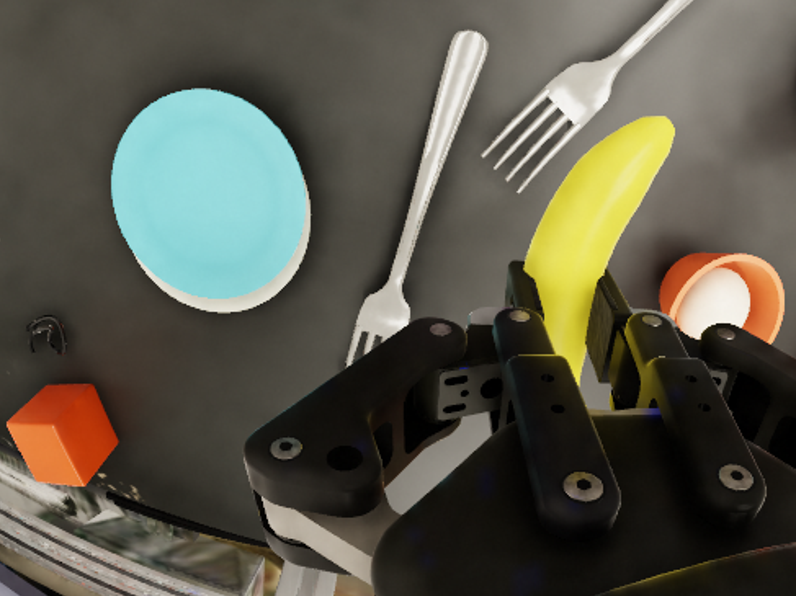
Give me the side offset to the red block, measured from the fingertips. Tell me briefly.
Estimate: 24.7 centimeters to the left.
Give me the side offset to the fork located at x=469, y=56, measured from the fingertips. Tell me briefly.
Estimate: 2.6 centimeters to the left.
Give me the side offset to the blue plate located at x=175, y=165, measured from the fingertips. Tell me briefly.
Estimate: 16.1 centimeters to the left.
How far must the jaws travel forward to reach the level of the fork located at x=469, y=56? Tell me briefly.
The fork located at x=469, y=56: 8.3 centimeters.
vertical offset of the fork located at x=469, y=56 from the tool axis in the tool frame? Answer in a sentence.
Go 6.9 centimeters up.
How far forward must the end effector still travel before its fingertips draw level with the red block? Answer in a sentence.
That'd be 1.5 centimeters.
